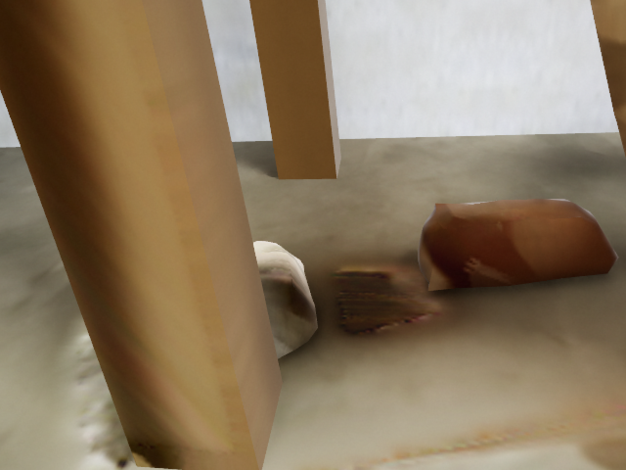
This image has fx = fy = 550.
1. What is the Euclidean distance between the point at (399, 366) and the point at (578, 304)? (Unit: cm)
roughly 11.2 cm
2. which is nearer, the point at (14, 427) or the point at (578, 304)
Going with the point at (14, 427).
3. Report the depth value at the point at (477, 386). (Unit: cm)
Somewhere near 25.3 cm.
